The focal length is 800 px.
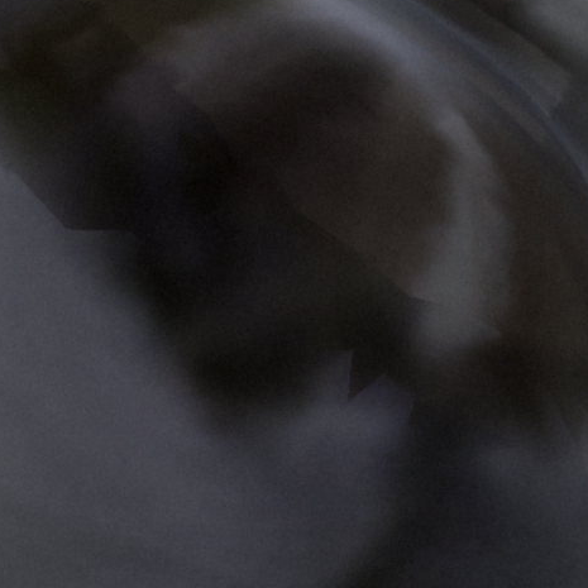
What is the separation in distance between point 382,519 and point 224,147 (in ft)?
0.08

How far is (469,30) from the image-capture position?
0.11 metres

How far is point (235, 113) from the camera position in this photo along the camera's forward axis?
0.05 metres

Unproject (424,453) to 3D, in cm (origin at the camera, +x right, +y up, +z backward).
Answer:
(0.8, -0.9, -4.7)

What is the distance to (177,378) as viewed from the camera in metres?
0.04

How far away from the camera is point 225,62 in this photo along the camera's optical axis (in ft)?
0.16

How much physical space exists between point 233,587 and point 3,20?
40mm

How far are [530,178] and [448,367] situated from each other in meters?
0.02

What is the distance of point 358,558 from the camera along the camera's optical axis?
0.163 feet

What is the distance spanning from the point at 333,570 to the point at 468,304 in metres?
0.02

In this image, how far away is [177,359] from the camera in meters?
0.04

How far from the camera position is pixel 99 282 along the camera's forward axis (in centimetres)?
4.5

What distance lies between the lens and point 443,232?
47 millimetres

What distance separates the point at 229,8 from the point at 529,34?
78 millimetres

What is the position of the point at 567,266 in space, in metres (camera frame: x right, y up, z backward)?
(0.018, 0.002, -0.052)

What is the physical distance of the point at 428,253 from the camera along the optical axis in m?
0.05

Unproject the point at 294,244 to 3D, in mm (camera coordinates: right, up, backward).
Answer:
(0, 3, -44)
